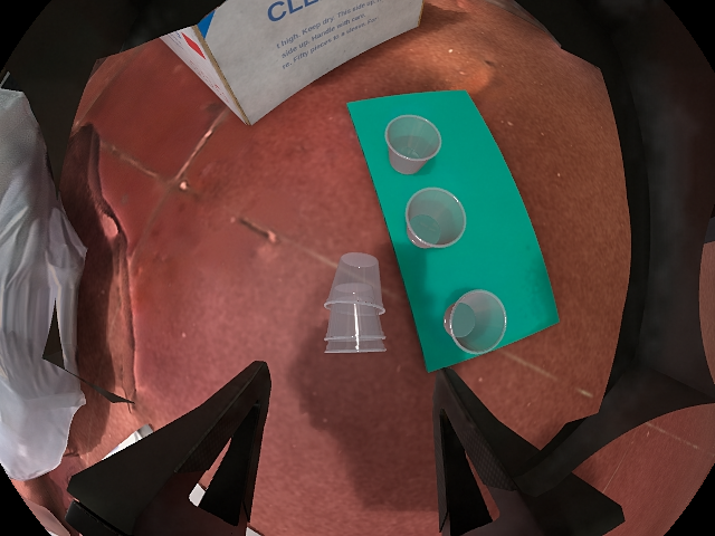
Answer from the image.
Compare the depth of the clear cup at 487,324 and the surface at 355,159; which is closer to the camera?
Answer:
the clear cup at 487,324
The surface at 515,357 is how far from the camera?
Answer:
200 millimeters
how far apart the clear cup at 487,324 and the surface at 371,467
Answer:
146 millimeters
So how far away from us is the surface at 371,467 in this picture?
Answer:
187 millimeters
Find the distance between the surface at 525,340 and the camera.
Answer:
203 millimeters
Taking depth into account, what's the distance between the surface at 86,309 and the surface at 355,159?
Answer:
324 millimeters
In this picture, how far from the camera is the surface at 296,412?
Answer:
194 millimeters
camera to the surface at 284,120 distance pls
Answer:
229 millimeters
